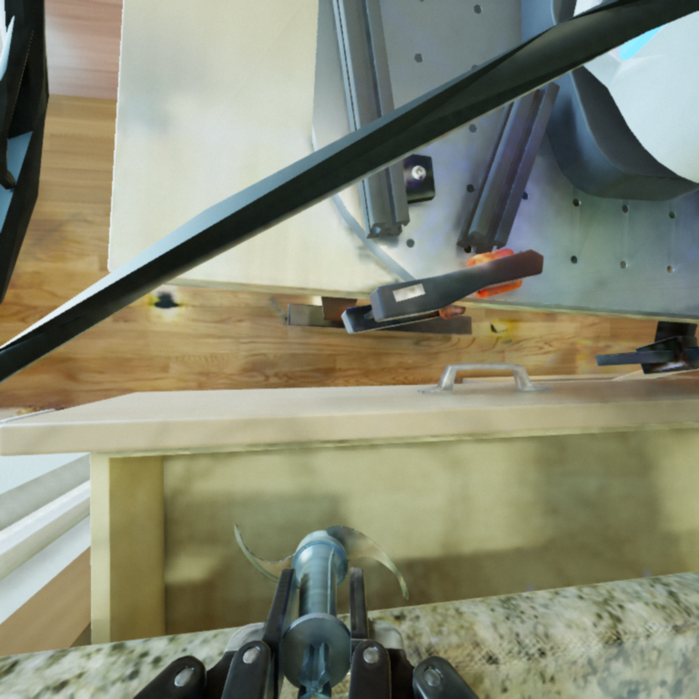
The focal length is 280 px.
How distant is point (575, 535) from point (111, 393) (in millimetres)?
1236

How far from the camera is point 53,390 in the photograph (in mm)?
933

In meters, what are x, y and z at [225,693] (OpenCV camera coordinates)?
(-0.035, 0.098, 0.080)

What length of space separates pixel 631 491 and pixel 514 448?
0.153m

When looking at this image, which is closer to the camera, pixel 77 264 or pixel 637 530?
pixel 637 530

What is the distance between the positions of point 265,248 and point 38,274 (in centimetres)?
123.1

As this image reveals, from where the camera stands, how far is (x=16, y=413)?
3.017ft

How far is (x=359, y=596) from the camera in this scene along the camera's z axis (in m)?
0.117

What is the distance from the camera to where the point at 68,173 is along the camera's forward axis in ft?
3.089

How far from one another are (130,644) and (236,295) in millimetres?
969

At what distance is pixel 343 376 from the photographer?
1.055m

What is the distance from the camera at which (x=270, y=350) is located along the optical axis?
1022mm

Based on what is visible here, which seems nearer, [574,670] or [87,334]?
[574,670]

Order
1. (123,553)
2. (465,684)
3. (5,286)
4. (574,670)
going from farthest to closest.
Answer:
(123,553) → (574,670) → (465,684) → (5,286)

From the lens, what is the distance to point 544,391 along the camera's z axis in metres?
0.261

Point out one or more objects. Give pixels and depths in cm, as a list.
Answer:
- food processor blade (303, 655): 10.4 cm

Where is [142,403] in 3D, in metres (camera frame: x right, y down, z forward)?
(-0.162, 0.042, 0.221)

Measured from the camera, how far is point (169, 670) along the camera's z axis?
0.284ft
